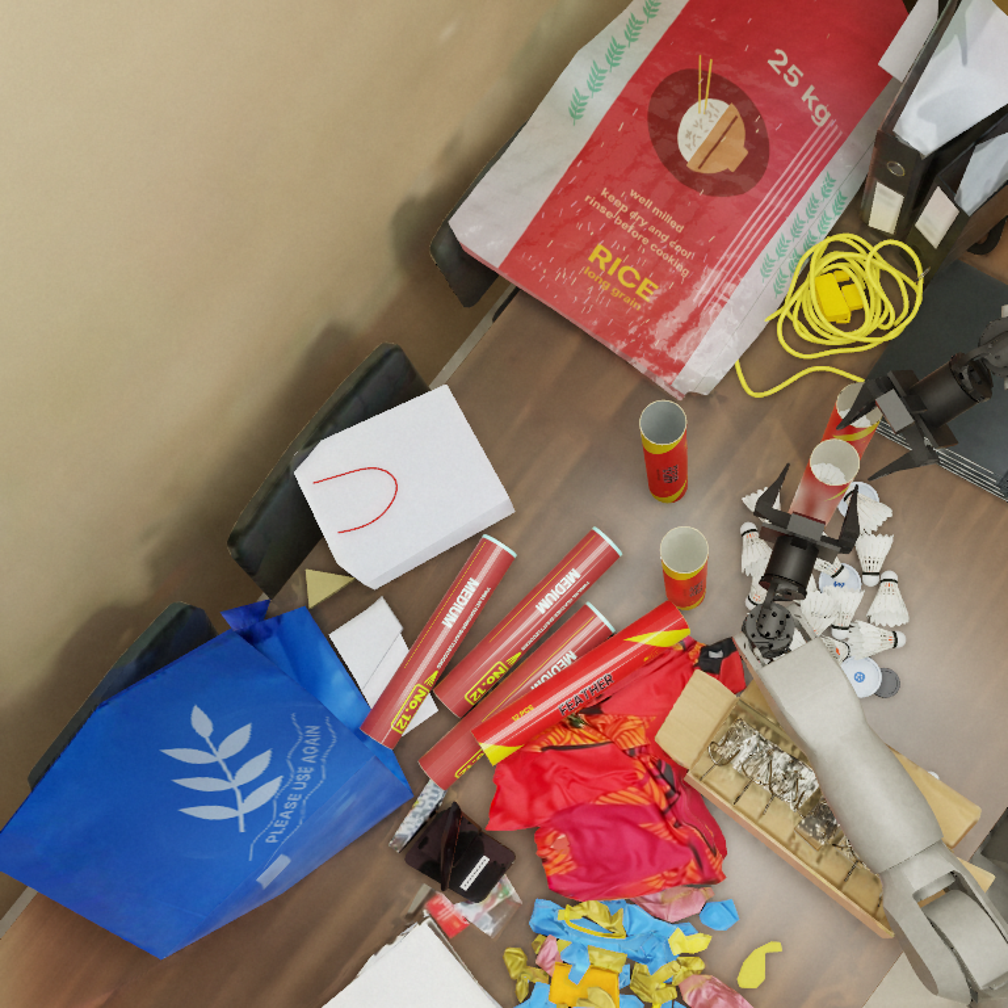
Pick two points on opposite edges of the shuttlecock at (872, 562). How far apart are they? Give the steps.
Actual size ≈ 7.6 cm
Edges: (872, 586), (874, 535)
Size in the image = √((874 − 872)² + (586 − 535)²) = 51 px
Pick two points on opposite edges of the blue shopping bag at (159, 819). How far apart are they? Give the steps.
Actual size ≈ 50.5 cm
Edges: (52, 899), (351, 679)
Size in the image = √((351 − 52)² + (899 − 679)²) = 371 px
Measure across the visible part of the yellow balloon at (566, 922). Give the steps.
Actual size ≈ 13.4 cm
Edges: (533, 913), (625, 938)
Size in the image = √((625 − 533)² + (938 − 913)²) = 95 px
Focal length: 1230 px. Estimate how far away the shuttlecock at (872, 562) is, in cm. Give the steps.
Distance = focal length × actual size ÷ size in the image = 1230 × 7.6 ÷ 51 = 183.3 cm
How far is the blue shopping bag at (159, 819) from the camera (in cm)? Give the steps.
Distance = focal length × actual size ÷ size in the image = 1230 × 50.5 ÷ 371 = 167.4 cm
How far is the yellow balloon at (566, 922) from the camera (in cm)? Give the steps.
Distance = focal length × actual size ÷ size in the image = 1230 × 13.4 ÷ 95 = 173.5 cm
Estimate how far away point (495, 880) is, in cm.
175.2
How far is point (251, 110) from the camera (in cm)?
163.0
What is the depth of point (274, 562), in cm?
201.2
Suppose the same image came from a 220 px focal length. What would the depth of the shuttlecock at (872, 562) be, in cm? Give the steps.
Distance = focal length × actual size ÷ size in the image = 220 × 7.6 ÷ 51 = 32.8 cm
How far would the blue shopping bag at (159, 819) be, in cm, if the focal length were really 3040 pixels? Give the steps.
Distance = focal length × actual size ÷ size in the image = 3040 × 50.5 ÷ 371 = 413.8 cm
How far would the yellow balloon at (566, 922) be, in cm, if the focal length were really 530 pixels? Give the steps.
Distance = focal length × actual size ÷ size in the image = 530 × 13.4 ÷ 95 = 74.8 cm
